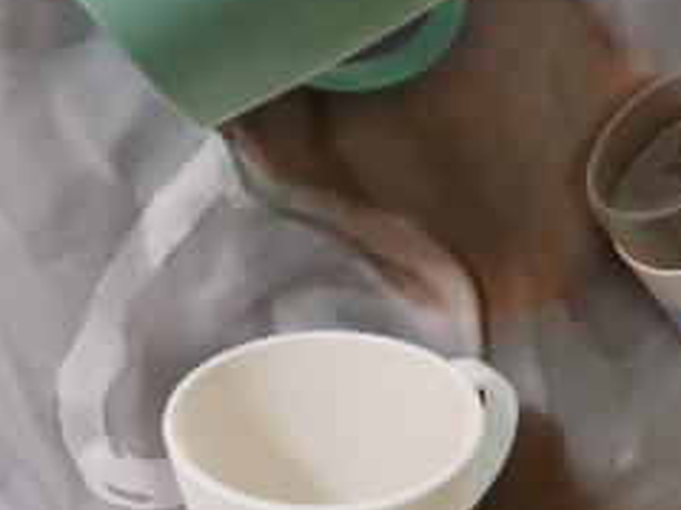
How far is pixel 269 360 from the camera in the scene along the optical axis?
0.627 ft

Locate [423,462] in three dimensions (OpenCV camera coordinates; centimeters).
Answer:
(2.5, 6.3, 18.8)

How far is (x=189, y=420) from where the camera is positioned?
6.53 inches

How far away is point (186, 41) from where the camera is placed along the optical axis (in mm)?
105

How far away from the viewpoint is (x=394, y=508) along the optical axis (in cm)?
12.4

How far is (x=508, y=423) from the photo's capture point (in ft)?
0.613

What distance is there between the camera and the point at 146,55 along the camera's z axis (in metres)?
0.105

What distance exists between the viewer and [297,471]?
20.5 cm

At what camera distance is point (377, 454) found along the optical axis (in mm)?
200

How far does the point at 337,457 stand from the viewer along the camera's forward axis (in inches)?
8.07
